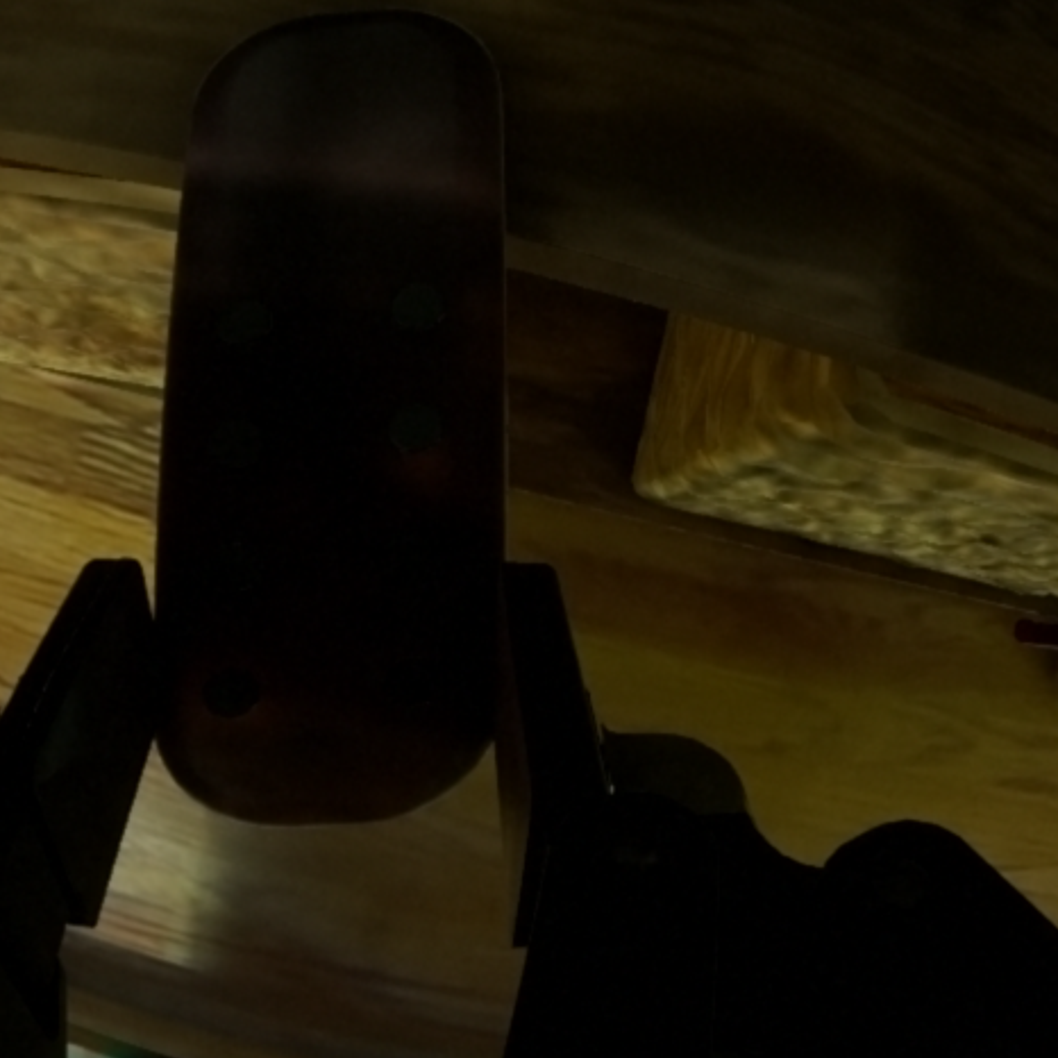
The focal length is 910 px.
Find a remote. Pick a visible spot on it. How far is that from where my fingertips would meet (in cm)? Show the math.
Where the fingertips would meet: at (325, 624), depth ≈ 10.4 cm
Remote: at (364, 332), depth ≈ 10.7 cm
Forward = object depth - fingertip depth = 10.7 - 10.4 = 0.3 cm
Right of the fingertips ≈ 0.4 cm
Down from the fingertips ≈ -3.4 cm
Total distance = sqrt(forward^2 + right^2 + down^2) = sqrt(0.3^2 + 0.4^2 + (-3.4)^2) = 3.4 cm
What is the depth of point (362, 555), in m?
0.10
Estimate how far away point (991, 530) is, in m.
0.29
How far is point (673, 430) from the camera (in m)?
0.41
